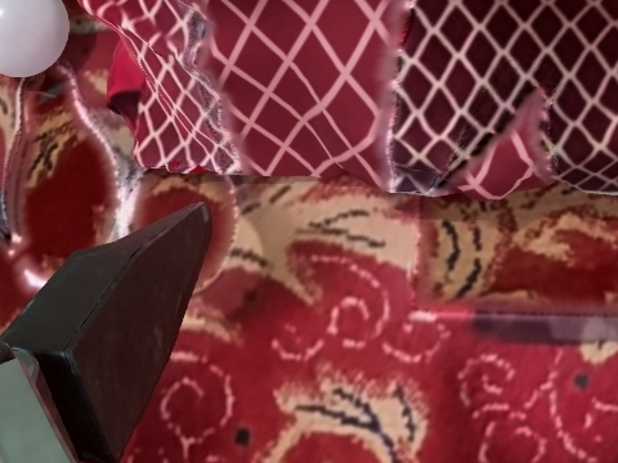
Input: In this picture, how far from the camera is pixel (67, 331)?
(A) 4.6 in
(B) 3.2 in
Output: B
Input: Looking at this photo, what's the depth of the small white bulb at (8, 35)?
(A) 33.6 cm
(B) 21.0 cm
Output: A
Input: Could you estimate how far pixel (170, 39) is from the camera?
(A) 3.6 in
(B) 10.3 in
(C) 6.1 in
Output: B
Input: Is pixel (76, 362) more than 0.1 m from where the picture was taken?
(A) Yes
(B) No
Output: B
